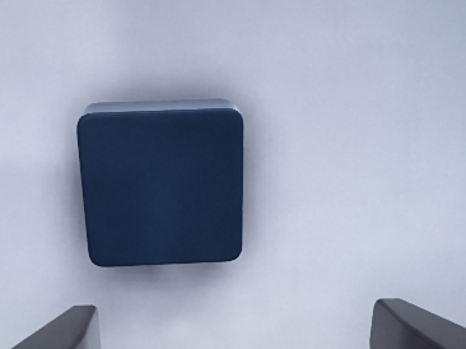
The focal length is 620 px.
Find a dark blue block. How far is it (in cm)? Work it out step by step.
Pixel: (186, 163)
Opposite edges: (159, 100), (165, 264)
Size in pixels = sqrt((165 - 159)**2 + (264 - 100)**2) = 164 px
True size ~ 3.3 cm
Depth = focal length * true size / size in pixels = 620 * 3.3 / 164 = 12.5 cm
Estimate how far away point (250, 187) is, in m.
0.136
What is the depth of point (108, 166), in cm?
12.0
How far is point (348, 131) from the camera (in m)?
0.132
